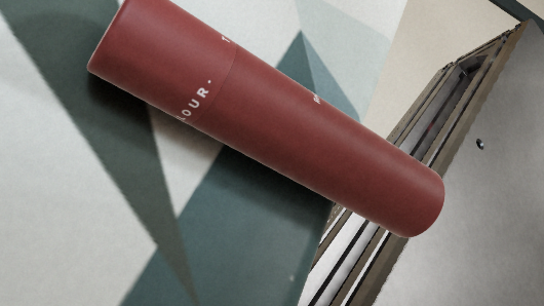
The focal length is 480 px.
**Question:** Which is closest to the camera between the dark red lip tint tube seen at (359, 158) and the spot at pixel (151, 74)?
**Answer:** The spot at pixel (151, 74) sits closer.

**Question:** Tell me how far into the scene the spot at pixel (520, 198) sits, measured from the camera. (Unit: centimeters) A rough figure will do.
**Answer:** Roughly 39 centimeters from the viewpoint.

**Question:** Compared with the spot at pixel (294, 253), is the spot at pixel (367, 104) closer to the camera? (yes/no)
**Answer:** no

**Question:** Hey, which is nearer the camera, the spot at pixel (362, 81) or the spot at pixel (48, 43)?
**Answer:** It's the spot at pixel (48, 43).

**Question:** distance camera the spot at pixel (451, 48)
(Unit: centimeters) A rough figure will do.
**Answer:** 124 centimeters, roughly.

